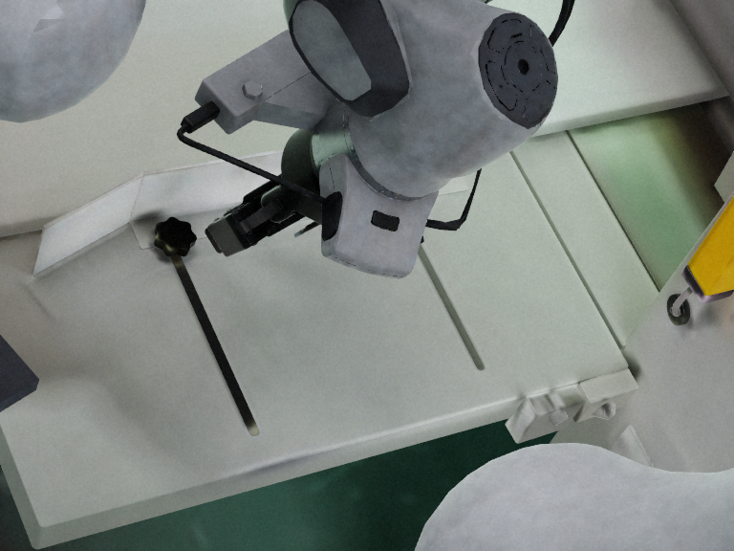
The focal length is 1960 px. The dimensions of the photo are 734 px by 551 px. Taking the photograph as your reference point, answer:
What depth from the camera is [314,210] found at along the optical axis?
135.6cm

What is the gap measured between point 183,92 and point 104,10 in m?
0.799

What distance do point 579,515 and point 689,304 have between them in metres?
0.855

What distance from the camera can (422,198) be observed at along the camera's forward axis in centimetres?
131.1

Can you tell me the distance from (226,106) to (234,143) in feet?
0.922

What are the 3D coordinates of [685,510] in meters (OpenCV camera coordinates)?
(0.103, 0.076, 0.637)

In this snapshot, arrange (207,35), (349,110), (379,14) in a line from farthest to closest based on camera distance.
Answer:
(207,35) → (349,110) → (379,14)

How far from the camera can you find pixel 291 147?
1.358 meters

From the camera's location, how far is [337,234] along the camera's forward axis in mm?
1282

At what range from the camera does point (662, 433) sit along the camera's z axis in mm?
1573

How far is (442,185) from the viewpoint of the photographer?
4.252ft

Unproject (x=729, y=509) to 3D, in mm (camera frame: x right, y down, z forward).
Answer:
(113, 73, 609)

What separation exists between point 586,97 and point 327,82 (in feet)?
1.710

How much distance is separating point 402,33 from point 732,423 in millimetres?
464

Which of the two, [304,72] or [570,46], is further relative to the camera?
[570,46]

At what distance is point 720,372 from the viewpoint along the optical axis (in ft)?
4.891

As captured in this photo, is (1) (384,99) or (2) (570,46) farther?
(2) (570,46)

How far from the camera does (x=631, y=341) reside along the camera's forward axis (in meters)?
1.586

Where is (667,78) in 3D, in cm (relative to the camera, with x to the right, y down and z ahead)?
(26.8, -17.5, 175.3)

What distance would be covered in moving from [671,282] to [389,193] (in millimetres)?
326

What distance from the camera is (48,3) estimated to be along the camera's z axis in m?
0.768

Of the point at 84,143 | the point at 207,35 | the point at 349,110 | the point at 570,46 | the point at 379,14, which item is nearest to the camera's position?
the point at 379,14

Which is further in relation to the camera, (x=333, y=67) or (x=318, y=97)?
(x=318, y=97)
